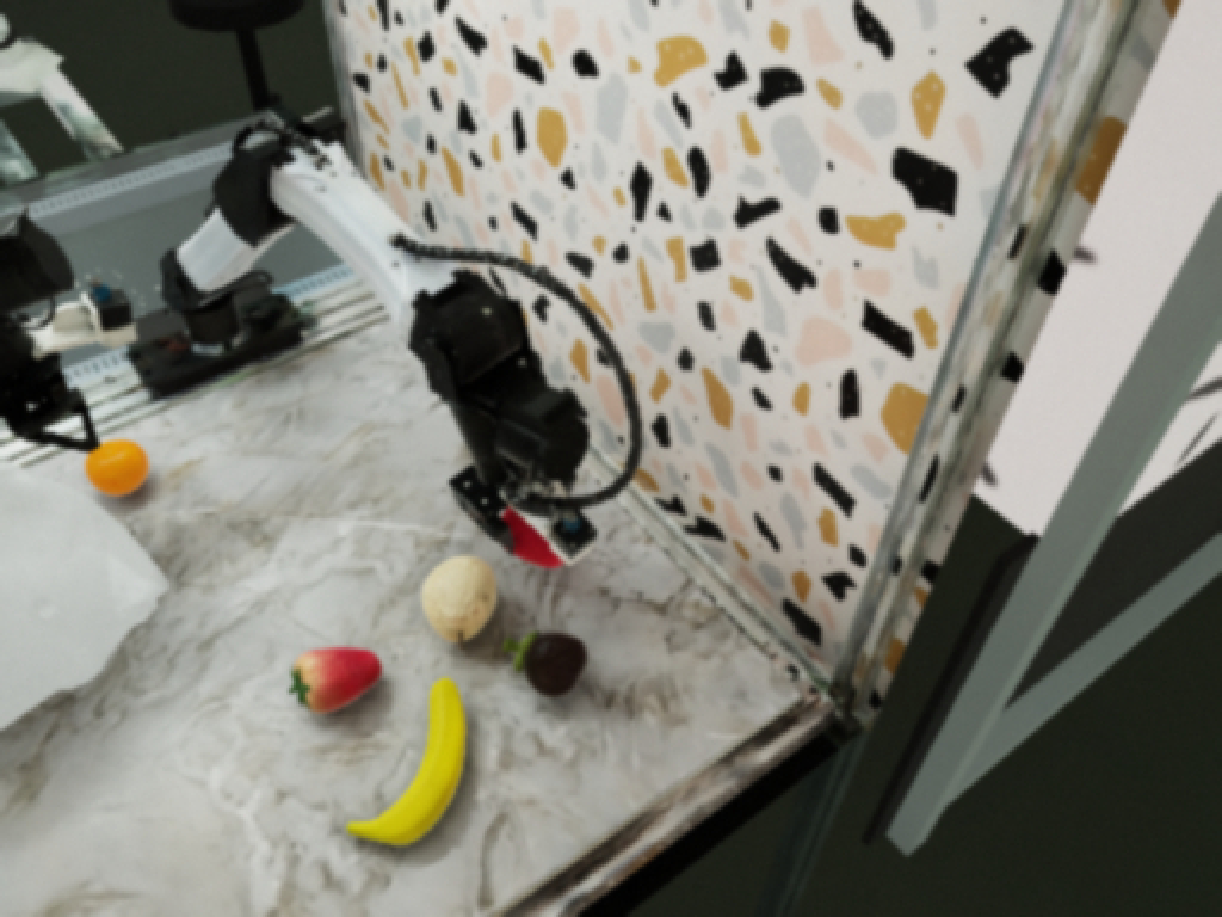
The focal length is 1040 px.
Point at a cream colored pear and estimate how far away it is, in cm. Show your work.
Position in the image: (454, 617)
Edges: (433, 627), (486, 563)
Span in pixels = √((486 − 433)² + (627 − 563)²) = 83 px
Physical span ≈ 7.7 cm
Distance from the camera = focal length × physical span ÷ span in pixels = 1040 × 7.7 ÷ 83 = 96.5 cm
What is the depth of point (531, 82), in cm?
106.2
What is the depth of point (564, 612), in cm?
102.3
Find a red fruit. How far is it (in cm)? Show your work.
Position in the image: (325, 672)
Edges: (294, 680), (379, 680)
Span in pixels = 379 − 294 = 85 px
Physical span ≈ 7.4 cm
Distance from the camera = focal length × physical span ÷ span in pixels = 1040 × 7.4 ÷ 85 = 90.5 cm
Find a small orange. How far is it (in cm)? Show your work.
Position in the image: (108, 466)
Edges: (95, 488), (138, 445)
Span in pixels = √((138 − 95)² + (488 − 445)²) = 61 px
Physical span ≈ 6.0 cm
Distance from the camera = focal length × physical span ÷ span in pixels = 1040 × 6.0 ÷ 61 = 102.3 cm
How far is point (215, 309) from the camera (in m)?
1.191
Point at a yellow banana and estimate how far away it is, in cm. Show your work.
Position in the image: (442, 715)
Edges: (381, 842), (462, 709)
Span in pixels = √((462 − 381)² + (842 − 709)²) = 156 px
Physical span ≈ 12.9 cm
Distance from the camera = focal length × physical span ÷ span in pixels = 1040 × 12.9 ÷ 156 = 86.0 cm
